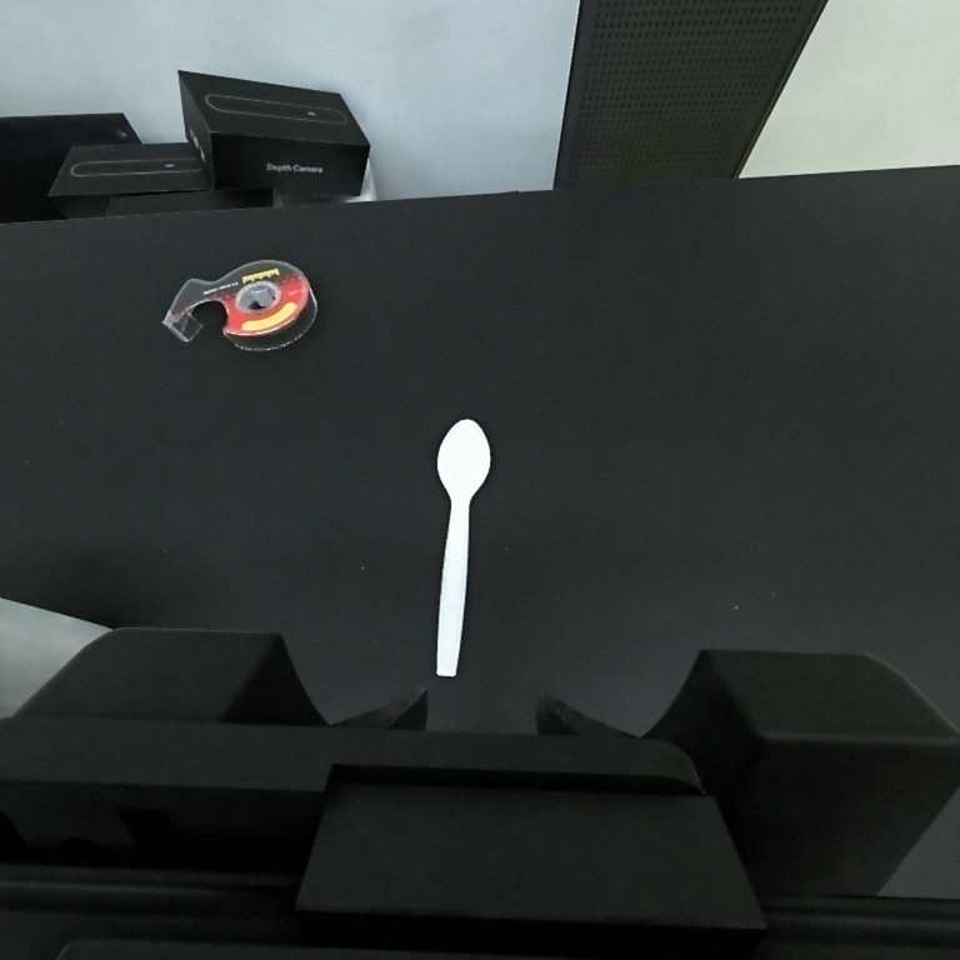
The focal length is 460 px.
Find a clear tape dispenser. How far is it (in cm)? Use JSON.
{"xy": [268, 331], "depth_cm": 29.2}
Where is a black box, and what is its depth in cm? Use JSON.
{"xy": [115, 171], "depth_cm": 58.5}
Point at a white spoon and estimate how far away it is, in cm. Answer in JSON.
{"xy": [454, 465], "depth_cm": 25.8}
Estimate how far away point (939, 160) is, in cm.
77.4
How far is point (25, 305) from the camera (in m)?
0.323
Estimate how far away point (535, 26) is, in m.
0.589
